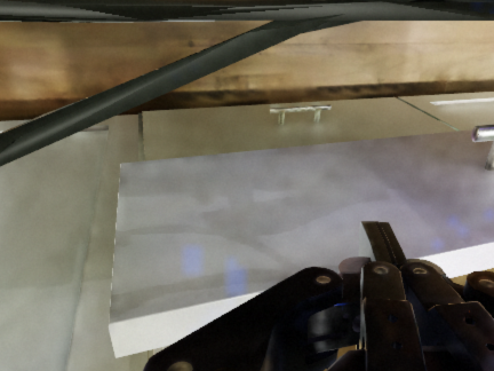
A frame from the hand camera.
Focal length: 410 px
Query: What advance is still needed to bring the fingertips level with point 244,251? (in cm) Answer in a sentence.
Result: Moving straight along its axis, the tool tip reaches the level of point 244,251 after 3.2 cm.
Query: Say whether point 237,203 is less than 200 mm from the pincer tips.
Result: yep
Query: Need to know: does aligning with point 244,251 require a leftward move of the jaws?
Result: yep
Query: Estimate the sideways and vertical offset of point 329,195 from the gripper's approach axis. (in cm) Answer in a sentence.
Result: It's 1.1 cm left and 1.1 cm down in the gripper's frame.
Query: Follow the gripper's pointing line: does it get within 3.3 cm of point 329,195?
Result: yep
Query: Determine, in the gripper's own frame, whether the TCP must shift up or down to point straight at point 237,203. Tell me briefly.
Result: You'd move down.
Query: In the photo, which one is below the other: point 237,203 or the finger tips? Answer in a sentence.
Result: The finger tips appear below point 237,203 in the photo.
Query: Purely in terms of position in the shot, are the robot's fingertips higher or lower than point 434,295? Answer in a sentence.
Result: In the shot, the robot's fingertips appear higher than point 434,295.
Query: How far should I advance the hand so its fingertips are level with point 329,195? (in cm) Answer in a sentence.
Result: Projected onto the approach axis, the distance from the fingertips to point 329,195 comes to 9.1 cm.
